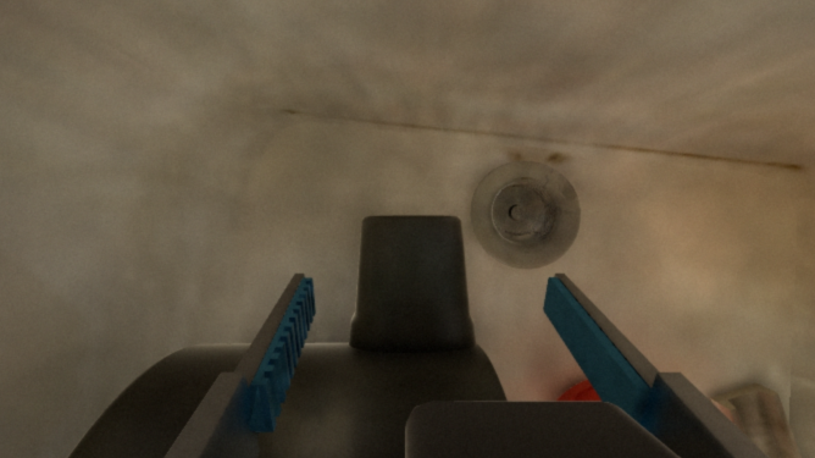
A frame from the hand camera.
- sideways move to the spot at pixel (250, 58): left: 9.2 centimetres
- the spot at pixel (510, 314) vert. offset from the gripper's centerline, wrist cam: down: 6.5 centimetres
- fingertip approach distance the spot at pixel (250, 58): 8.0 centimetres
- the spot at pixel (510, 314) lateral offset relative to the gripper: right: 6.2 centimetres
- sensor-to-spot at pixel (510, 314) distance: 21.0 centimetres
